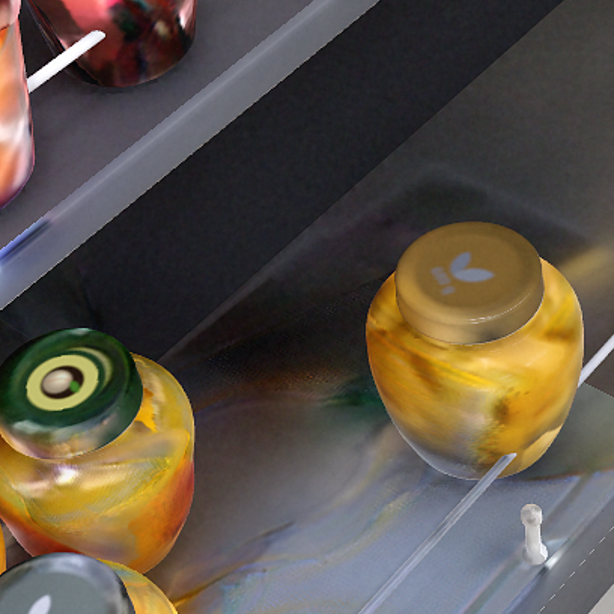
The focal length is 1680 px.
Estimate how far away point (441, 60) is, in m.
1.242
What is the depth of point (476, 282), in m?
0.943
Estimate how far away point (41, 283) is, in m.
1.090
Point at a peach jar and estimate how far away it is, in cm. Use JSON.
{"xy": [482, 322], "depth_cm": 92.2}
